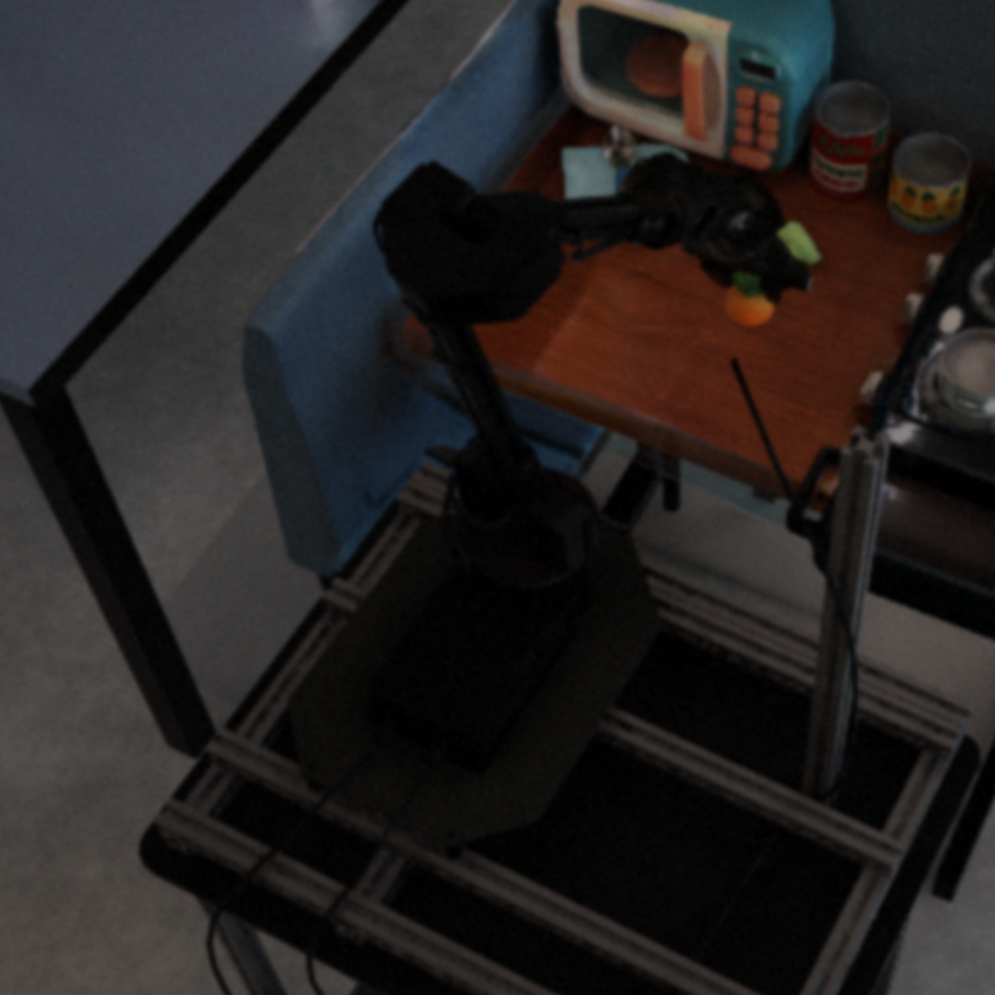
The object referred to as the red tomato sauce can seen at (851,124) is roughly 0.1m long.
